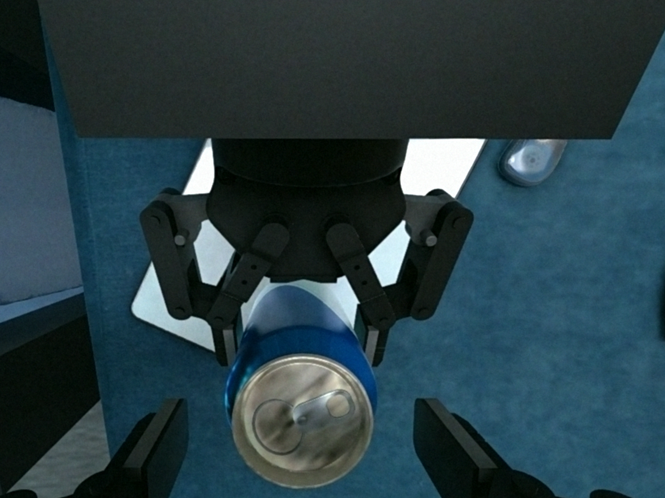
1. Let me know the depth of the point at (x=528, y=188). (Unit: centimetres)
33.9 centimeters
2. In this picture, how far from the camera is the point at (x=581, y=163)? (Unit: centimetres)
34.4 centimeters
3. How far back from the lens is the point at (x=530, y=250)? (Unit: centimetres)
34.5 centimeters
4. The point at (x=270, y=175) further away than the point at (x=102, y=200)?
no
